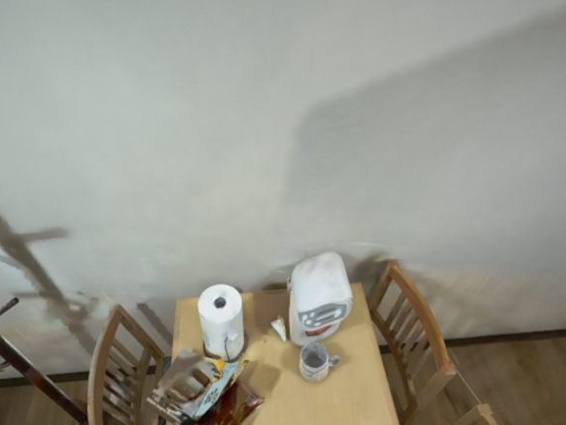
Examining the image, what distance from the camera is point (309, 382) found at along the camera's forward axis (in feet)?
4.81

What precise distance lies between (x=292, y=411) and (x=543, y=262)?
48.05 inches

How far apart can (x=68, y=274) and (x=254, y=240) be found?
2.392ft

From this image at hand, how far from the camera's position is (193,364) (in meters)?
1.43

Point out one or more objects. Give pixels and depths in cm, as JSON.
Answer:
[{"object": "paper towel roll", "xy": [213, 311], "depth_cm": 133.6}, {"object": "marbled mug", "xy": [312, 359], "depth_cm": 151.7}, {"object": "chair", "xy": [397, 275], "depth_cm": 166.1}, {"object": "snack bag", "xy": [195, 389], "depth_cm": 134.0}, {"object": "white hot water dispenser", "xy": [314, 281], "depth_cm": 145.9}]

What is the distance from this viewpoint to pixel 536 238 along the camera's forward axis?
1689 mm

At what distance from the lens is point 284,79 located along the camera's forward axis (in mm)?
1081

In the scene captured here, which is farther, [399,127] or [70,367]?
[70,367]

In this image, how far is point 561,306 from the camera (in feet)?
6.94

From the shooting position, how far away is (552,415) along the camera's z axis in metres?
2.11

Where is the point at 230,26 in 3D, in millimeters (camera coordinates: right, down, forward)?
(-122, -430, 969)

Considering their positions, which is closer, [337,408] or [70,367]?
[337,408]

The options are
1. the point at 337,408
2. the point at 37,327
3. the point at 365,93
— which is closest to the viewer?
the point at 365,93

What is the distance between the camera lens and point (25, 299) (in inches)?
65.58

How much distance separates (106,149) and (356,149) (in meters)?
0.73

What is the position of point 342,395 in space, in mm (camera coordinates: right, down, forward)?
(199, 616, 1432)

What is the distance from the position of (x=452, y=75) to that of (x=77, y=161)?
1064 millimetres

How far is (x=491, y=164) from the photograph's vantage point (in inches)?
54.16
